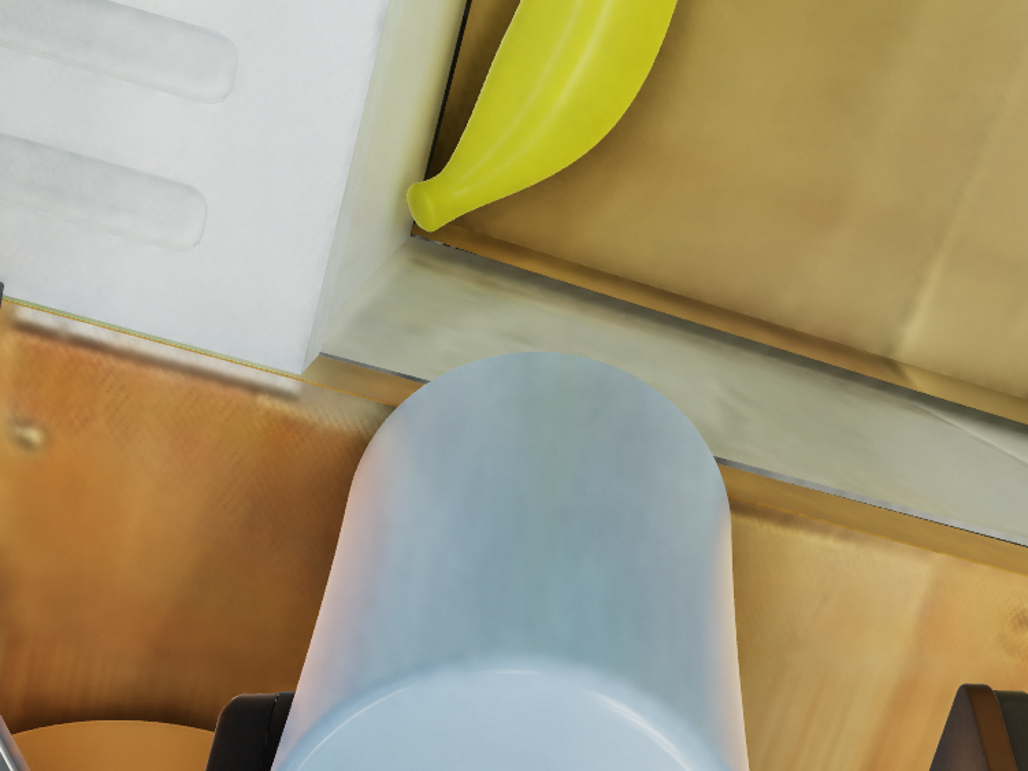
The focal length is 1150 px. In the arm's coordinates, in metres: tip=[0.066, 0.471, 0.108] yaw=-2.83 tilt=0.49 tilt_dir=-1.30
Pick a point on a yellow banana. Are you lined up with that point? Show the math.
Yellow banana: pixel (590, 52)
Spot straight below the gripper: (620, 547)
Gap right in the image: about -0.003 m
Gap up in the image: about 0.062 m
Image right, in the arm's axes = (cos(yaw), sin(yaw)) = (cos(-2.83), sin(-2.83)) = (-0.952, -0.307)
Image up, in the arm's axes = (-sin(yaw), cos(yaw)) = (0.307, -0.952)
Move = gap right * image right + gap up * image up = -0.003 * (-0.952, -0.307) + 0.062 * (0.307, -0.952) = (0.022, -0.058) m
Target = tip + move = (0.066, 0.471) + (0.022, -0.058) = (0.088, 0.413) m
Length of the move = sqrt(0.022^2 + (-0.058)^2) = 0.062 m
Lined up (within 0.02 m)? 0.062 >= 0.02, so no
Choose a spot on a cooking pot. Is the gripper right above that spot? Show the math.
Cooking pot: pixel (123, 767)
Spot straight below the gripper: (620, 547)
Gap right in the image: about -0.061 m
Gap up in the image: about -0.021 m
Image right, in the arm's axes = (cos(yaw), sin(yaw)) = (cos(-2.83), sin(-2.83)) = (-0.952, -0.307)
Image up, in the arm's axes = (-sin(yaw), cos(yaw)) = (0.307, -0.952)
Move = gap right * image right + gap up * image up = -0.061 * (-0.952, -0.307) + (-0.021) * (0.307, -0.952) = (0.052, 0.039) m
Target = tip + move = (0.066, 0.471) + (0.052, 0.039) = (0.118, 0.510) m
Length of the move = sqrt(0.052^2 + 0.039^2) = 0.065 m
Lined up (within 0.02 m)? 0.065 >= 0.02, so no
